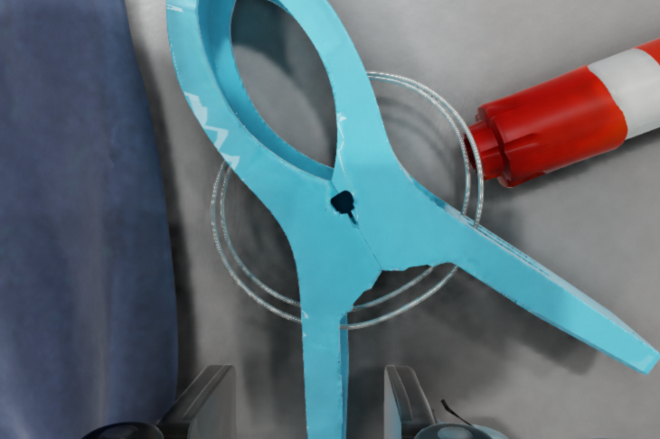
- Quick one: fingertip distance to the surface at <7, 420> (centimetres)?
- 7.5 cm
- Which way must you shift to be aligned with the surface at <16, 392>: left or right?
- left
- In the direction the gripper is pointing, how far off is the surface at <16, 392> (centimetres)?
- 0.5 cm
